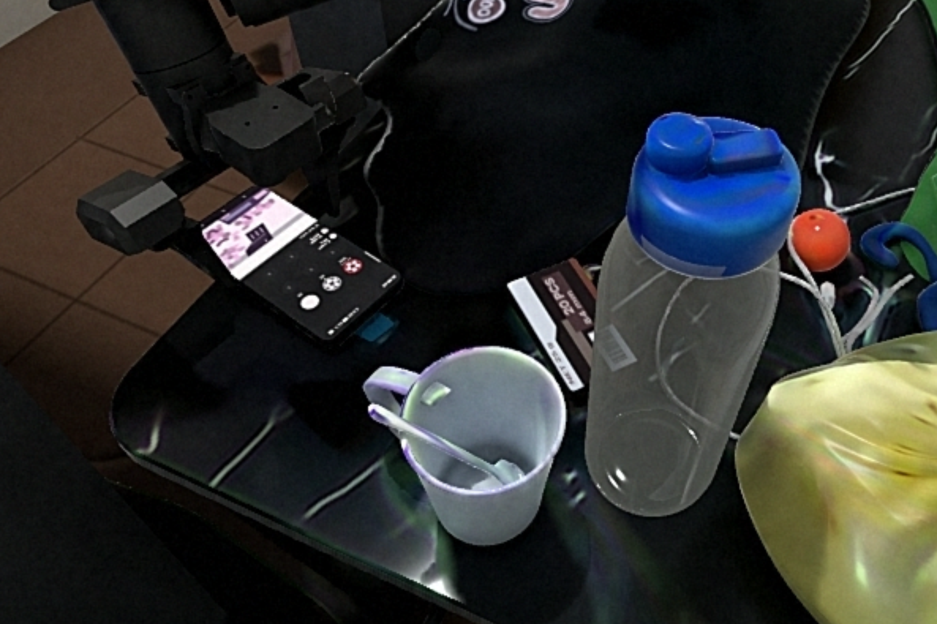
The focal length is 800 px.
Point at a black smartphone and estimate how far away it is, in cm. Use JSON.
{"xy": [310, 288], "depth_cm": 55.0}
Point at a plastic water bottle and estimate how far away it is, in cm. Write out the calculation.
Location: (650, 406)
Opposite edges: (592, 355), (745, 393)
Apparent size = sqrt((745 - 592)**2 + (393 - 355)**2) = 158 px
Actual size ~ 7.3 cm
Distance from the camera = focal length * actual size / apparent size = 800 * 7.3 / 158 = 37.0 cm
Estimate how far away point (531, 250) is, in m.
0.585
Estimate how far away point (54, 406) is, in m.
1.191
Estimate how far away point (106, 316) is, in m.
1.305
